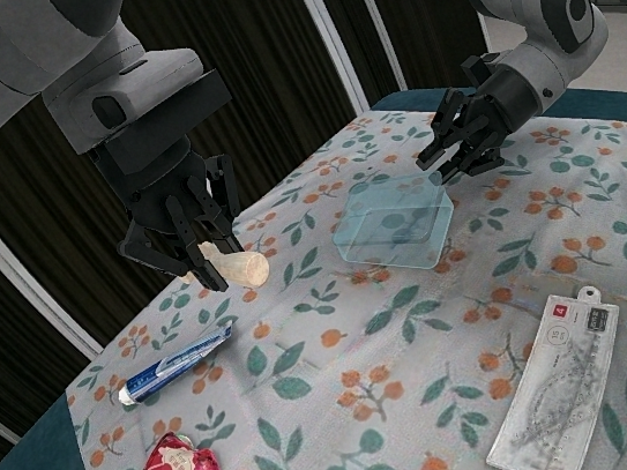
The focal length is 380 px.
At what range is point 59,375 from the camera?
2.686 feet

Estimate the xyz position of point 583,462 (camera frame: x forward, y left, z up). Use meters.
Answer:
(0.204, -0.207, -0.171)

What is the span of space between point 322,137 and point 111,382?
34.25 inches

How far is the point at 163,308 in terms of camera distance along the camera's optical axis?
60.8cm

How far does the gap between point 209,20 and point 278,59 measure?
0.219 metres

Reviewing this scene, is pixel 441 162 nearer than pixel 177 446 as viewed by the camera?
No

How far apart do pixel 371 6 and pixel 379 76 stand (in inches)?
12.44

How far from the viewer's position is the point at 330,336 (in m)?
0.420

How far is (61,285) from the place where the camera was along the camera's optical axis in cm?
78.3

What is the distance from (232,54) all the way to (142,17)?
0.855 feet

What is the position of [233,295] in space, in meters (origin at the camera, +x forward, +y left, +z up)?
(0.556, 0.118, -0.089)

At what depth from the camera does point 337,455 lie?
0.998ft

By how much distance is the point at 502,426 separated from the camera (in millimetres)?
256

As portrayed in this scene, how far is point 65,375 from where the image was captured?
82.4 centimetres

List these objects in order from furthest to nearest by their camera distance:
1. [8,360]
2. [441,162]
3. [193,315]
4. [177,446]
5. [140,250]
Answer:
[8,360] → [441,162] → [193,315] → [177,446] → [140,250]

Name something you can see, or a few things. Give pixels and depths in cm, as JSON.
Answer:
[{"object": "beige wooden toy", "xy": [249, 263], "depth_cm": 31.4}, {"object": "white ruler set package", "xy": [573, 350], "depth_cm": 27.2}, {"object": "light blue plastic box", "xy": [373, 255], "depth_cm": 47.2}]

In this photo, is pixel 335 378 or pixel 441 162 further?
pixel 441 162

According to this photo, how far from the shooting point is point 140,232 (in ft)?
0.925
